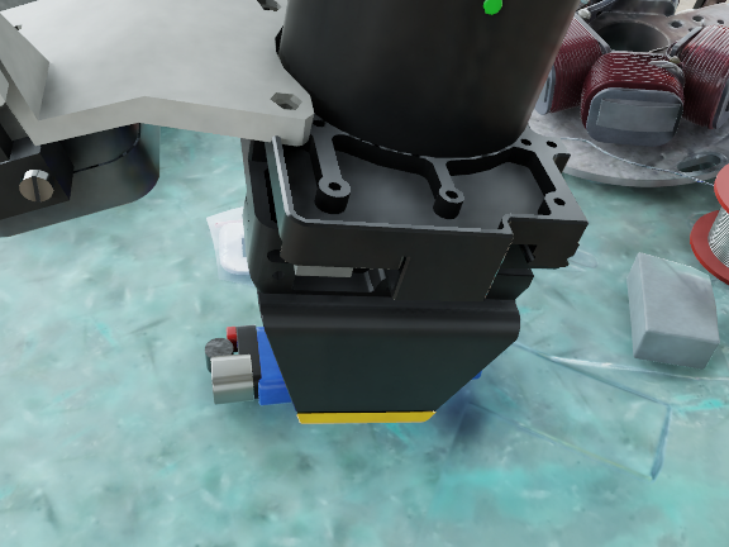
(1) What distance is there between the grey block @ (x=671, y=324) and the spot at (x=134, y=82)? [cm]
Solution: approx. 17.8 cm
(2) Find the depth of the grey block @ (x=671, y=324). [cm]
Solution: approx. 24.6 cm
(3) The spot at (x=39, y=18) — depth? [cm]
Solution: approx. 17.2 cm
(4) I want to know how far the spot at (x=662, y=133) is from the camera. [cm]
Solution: approx. 31.2 cm
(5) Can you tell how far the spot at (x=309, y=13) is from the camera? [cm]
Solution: approx. 15.0 cm
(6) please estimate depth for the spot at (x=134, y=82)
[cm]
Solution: approx. 14.5 cm
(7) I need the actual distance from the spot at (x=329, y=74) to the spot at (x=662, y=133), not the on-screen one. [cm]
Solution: approx. 20.3 cm
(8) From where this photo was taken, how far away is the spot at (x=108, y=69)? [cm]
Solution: approx. 15.1 cm
